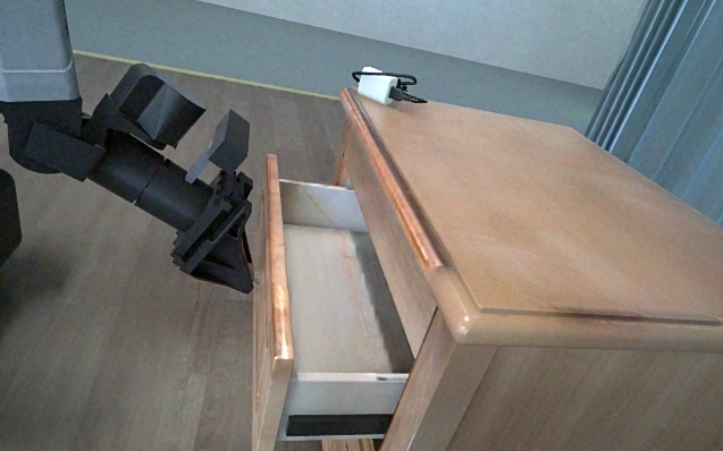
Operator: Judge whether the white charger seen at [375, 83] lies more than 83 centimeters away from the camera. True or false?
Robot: false
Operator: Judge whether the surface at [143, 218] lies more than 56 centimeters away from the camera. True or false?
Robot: true
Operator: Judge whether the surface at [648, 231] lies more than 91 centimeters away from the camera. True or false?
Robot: false
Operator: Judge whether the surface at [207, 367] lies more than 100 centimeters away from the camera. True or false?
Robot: false
